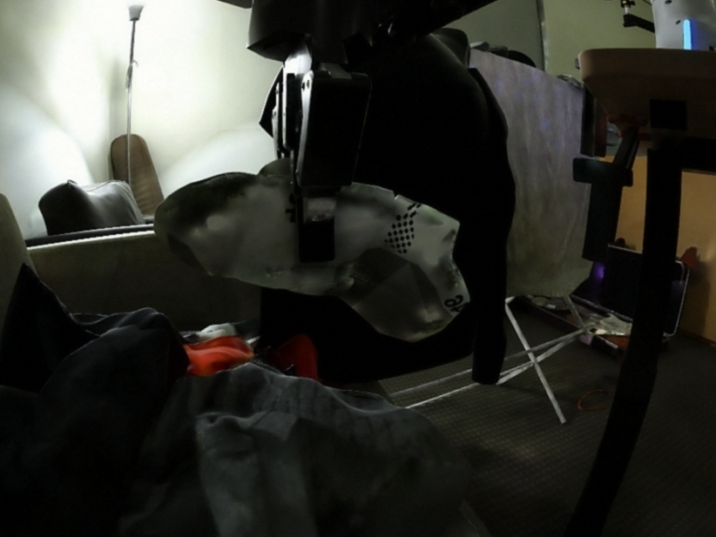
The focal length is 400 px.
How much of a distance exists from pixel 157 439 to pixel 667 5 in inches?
31.63

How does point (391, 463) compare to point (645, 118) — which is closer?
point (391, 463)

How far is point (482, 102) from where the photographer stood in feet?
1.795

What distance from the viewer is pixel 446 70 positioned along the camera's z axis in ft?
1.751

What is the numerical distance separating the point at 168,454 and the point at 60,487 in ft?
0.278

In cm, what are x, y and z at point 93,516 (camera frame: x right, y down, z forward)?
(-16.4, 14.9, 17.1)

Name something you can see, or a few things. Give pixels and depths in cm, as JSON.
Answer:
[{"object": "dark grey clothing", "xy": [212, 476], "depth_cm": 22.1}, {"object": "rack", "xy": [528, 351], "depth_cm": 91.9}]

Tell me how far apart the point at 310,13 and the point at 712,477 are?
1.366 metres

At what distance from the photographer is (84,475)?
0.189 metres

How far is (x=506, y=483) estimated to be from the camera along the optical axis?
88.2 cm

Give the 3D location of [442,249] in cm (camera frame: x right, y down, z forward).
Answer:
(5.1, -1.2, 23.7)

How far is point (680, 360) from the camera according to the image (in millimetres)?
1410

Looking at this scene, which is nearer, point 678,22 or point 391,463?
point 391,463

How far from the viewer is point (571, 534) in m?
0.598

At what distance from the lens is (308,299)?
570 mm

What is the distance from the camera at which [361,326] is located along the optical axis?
0.548 m

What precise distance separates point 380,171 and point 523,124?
1.471ft

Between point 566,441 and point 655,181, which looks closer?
point 655,181
